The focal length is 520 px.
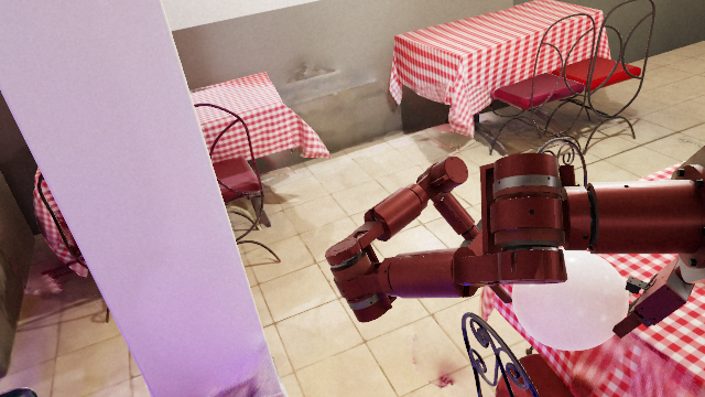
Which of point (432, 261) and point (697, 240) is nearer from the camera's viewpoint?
point (697, 240)

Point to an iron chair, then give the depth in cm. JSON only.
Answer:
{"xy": [561, 139], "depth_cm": 170.1}

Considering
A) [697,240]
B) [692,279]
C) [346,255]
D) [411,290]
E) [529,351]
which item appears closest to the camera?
[697,240]

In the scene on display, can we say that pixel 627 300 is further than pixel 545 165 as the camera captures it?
Yes

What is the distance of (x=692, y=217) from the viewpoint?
24.34 inches

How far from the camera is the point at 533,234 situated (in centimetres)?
65.5

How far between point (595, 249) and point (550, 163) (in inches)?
4.82

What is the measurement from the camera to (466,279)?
73.1 centimetres

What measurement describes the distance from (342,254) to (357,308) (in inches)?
4.05

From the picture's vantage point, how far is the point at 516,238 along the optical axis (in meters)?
0.663

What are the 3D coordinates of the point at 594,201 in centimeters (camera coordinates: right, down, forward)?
(31.3, 0.4, 67.9)

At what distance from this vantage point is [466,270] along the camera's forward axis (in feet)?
2.407

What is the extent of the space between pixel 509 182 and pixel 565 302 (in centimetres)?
40.1

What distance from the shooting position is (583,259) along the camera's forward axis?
1.007 metres

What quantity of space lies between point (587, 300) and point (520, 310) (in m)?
0.129

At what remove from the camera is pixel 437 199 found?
3.571ft

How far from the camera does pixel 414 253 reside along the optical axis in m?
0.817

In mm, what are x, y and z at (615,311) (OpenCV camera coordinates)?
(488, 210, 975)
